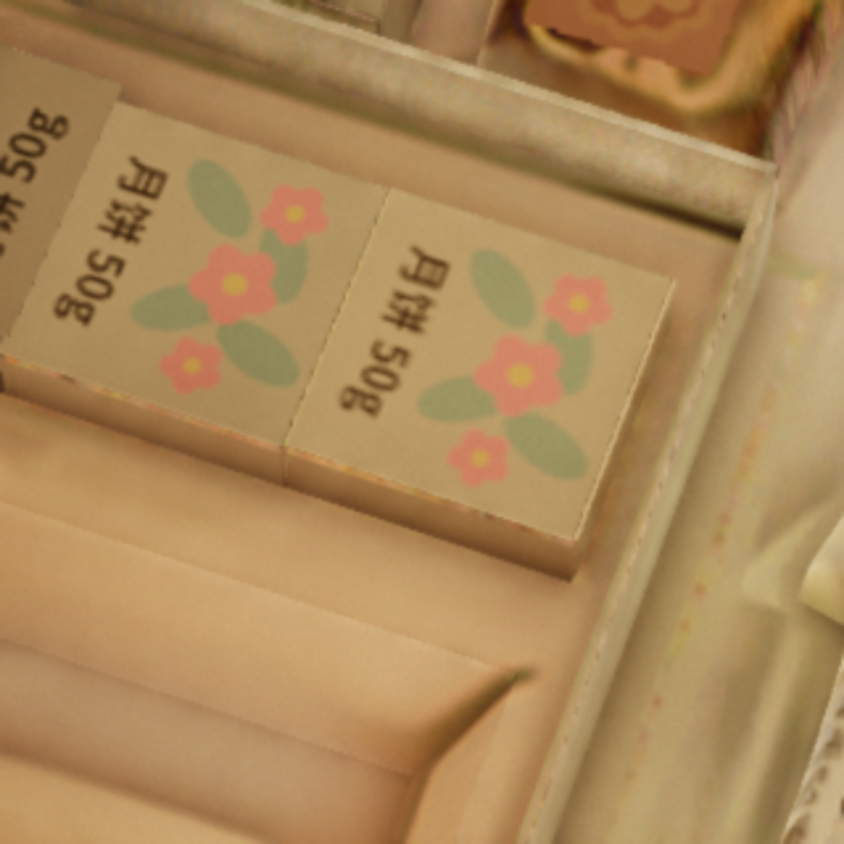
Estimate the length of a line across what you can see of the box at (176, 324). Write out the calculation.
Real span ≈ 9.1 cm
Edges: (139, 437), (238, 140)
Span in the image = sqrt((238 - 139)^2 + (437 - 140)^2) = 313 px
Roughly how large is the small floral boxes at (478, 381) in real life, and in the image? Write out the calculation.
Real span ≈ 9.2 cm
Edges: (427, 535), (528, 232)
Span in the image = sqrt((528 - 427)^2 + (535 - 232)^2) = 319 px
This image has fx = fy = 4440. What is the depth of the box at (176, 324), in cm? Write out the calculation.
Depth = focal length * real span / span in the image = 4440 * 9.1 / 313 = 129.1 cm
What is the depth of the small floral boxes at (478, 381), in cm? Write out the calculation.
Depth = focal length * real span / span in the image = 4440 * 9.2 / 319 = 128.1 cm
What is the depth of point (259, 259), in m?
1.269
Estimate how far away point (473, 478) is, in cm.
124.3
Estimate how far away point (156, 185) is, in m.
1.277
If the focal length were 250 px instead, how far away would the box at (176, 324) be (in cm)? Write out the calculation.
Depth = focal length * real span / span in the image = 250 * 9.1 / 313 = 7.3 cm
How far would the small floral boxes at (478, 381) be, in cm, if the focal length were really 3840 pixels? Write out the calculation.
Depth = focal length * real span / span in the image = 3840 * 9.2 / 319 = 110.7 cm
